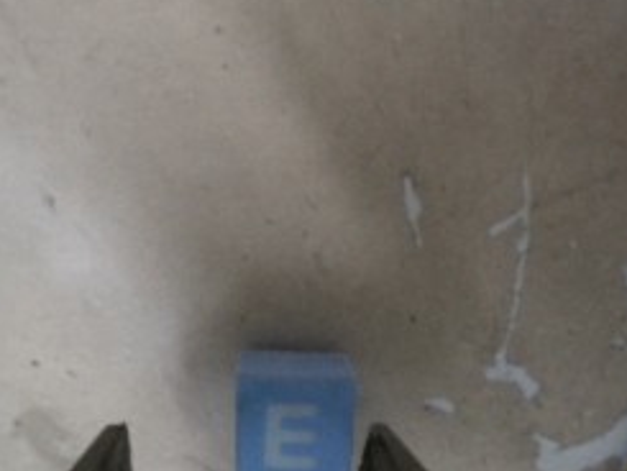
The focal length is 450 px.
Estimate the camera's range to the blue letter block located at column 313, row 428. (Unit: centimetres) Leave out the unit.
10.6

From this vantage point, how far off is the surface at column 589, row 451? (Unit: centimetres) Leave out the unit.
13.5

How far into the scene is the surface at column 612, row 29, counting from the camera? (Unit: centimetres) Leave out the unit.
11.5

